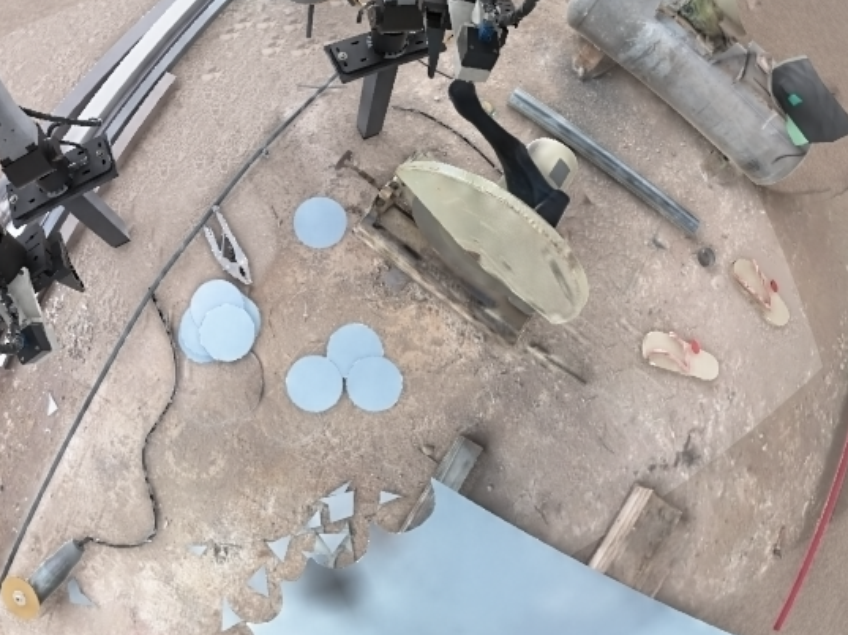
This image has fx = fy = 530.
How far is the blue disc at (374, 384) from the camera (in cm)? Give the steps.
Real span ≈ 11.8 cm
Edge pixels: (374, 355), (374, 411)
Span in pixels = 411 − 355 = 56 px
Depth = focal length × real span ÷ span in pixels = 530 × 11.8 ÷ 56 = 111.7 cm
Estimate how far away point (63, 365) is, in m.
0.930
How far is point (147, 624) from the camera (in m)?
0.835
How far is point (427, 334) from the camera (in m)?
1.118
